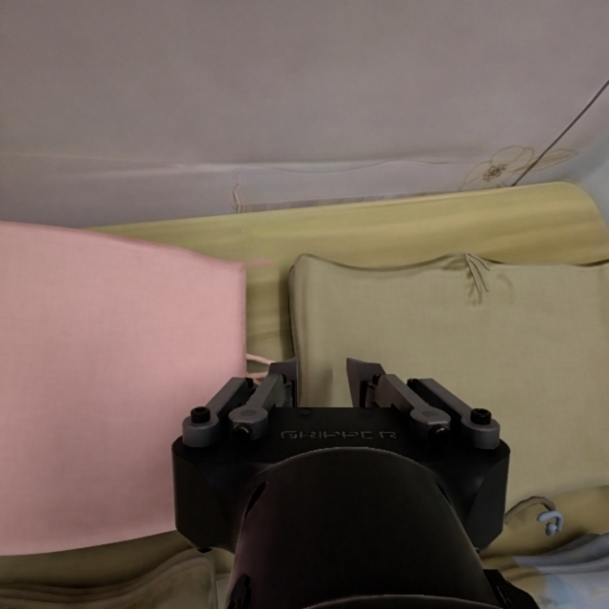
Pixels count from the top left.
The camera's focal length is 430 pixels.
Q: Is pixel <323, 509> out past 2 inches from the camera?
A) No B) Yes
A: B) Yes
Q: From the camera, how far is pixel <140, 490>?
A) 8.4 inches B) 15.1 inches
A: A) 8.4 inches
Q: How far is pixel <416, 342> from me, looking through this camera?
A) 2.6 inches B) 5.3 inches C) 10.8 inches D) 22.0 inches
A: C) 10.8 inches
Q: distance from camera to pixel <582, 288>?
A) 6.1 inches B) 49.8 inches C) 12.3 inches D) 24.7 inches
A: C) 12.3 inches
